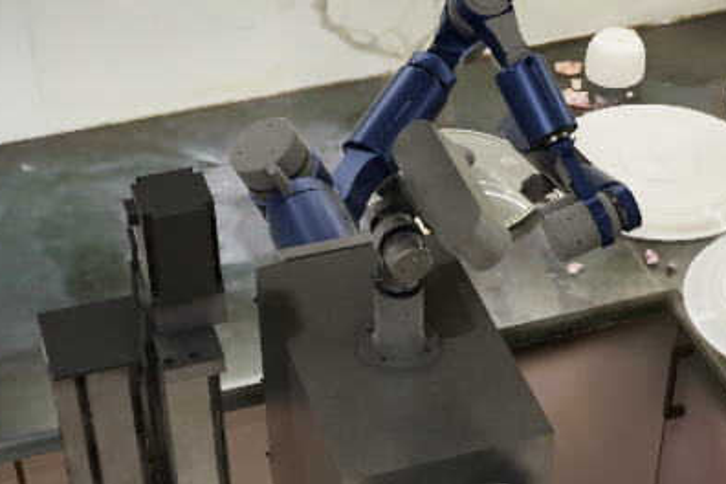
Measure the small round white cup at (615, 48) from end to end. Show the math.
Real span ≈ 8.7 cm
Edges: (615, 27), (615, 87)
Span in the image = 87 - 27 = 60 px
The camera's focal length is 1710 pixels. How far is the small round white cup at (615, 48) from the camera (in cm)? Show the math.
Distance from the camera = focal length · real span / span in the image = 1710 · 8.7 / 60 = 247.9 cm
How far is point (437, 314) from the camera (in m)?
1.48
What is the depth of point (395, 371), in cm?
142.4
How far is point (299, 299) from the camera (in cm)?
149.3
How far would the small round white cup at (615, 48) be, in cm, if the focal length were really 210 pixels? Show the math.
Distance from the camera = focal length · real span / span in the image = 210 · 8.7 / 60 = 30.4 cm
